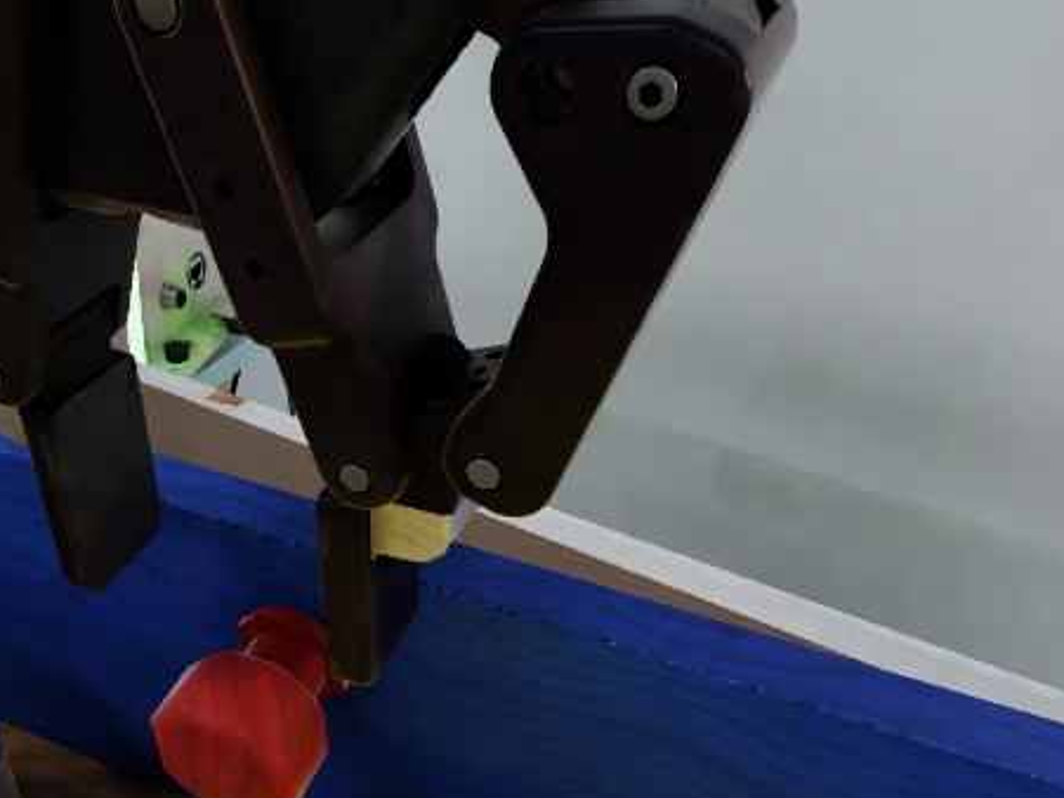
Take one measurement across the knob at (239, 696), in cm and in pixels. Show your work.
Physical size: about 3.1 cm
Opposite edges: (193, 663), (323, 757)
Size in the image = sqrt((323 - 193)^2 + (757 - 663)^2) = 160 px
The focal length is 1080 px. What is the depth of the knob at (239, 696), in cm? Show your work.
Depth = focal length * physical size / size in the image = 1080 * 3.1 / 160 = 20.9 cm
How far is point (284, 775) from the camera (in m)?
0.20
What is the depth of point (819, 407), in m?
0.96
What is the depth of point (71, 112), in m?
0.12
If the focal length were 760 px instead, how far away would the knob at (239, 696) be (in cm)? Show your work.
Depth = focal length * physical size / size in the image = 760 * 3.1 / 160 = 14.7 cm
